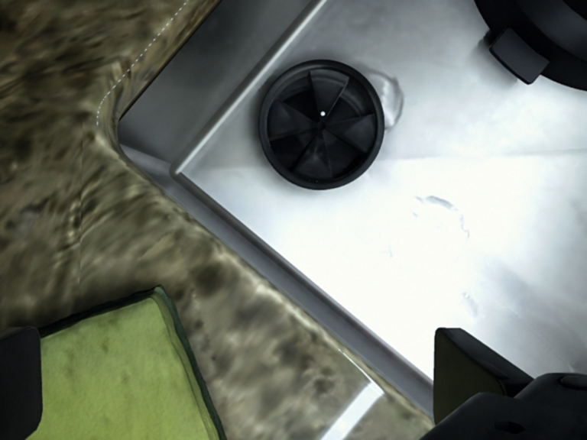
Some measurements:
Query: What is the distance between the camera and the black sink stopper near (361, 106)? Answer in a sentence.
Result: From where the picture was taken, the black sink stopper near (361, 106) is about 34.5cm away.
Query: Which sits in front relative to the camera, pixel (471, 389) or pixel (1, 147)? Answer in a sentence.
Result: Between pixel (471, 389) and pixel (1, 147), the lens is nearest to pixel (471, 389).
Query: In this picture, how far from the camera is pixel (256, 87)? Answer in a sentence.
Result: The camera sees pixel (256, 87) at a depth of 34.5cm.
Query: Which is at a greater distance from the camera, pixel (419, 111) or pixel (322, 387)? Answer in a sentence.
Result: Between pixel (419, 111) and pixel (322, 387), the more distant from the lens is pixel (419, 111).
